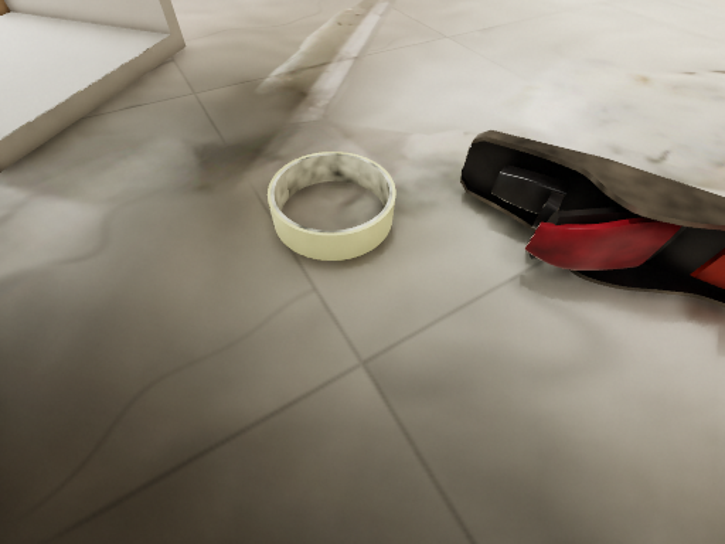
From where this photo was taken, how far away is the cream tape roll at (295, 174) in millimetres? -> about 244 millimetres
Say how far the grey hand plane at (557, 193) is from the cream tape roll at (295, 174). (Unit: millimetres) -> about 169 millimetres
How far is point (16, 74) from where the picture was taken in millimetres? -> about 318 millimetres
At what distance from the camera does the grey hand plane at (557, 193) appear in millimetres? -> about 200 millimetres
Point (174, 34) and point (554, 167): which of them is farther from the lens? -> point (174, 34)
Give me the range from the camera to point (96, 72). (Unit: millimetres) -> about 324 millimetres
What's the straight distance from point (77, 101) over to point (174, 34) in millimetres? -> about 151 millimetres
